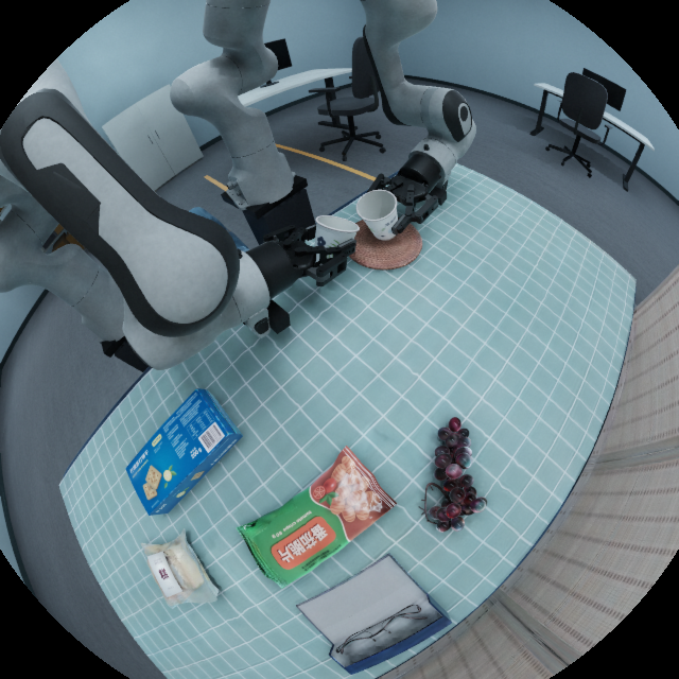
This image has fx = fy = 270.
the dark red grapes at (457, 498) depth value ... 26.8 centimetres
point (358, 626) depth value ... 22.6 centimetres
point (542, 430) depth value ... 31.4 centimetres
